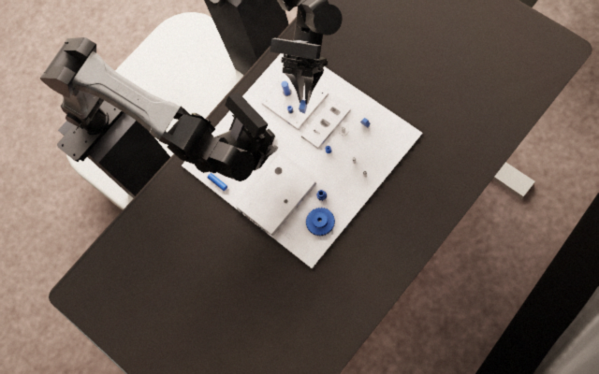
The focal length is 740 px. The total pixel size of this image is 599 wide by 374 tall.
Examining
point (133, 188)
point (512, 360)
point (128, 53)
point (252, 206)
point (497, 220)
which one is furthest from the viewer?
point (128, 53)

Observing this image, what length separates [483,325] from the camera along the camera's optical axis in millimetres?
2224

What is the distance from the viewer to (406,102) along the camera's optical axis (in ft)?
5.435

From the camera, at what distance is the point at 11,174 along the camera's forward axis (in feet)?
8.550

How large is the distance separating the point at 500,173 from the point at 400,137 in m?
0.829

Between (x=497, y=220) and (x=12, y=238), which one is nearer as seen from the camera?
(x=497, y=220)

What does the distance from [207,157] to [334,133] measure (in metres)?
0.398

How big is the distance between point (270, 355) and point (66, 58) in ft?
2.302

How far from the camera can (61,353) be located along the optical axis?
236.9 cm

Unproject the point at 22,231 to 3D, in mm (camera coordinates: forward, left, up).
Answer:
(2528, 942, -151)

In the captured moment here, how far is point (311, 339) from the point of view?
1.513 meters

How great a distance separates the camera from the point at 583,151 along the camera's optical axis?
235.8 centimetres

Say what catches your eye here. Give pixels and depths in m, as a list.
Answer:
- large blue gear (313, 227): 1.573 m

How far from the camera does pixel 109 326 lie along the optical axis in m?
1.578

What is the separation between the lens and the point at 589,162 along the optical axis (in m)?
2.345

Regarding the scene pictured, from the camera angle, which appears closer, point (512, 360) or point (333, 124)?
point (333, 124)

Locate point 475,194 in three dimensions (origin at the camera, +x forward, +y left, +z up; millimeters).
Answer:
(1567, -372, -15)

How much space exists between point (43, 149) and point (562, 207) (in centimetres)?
176.4
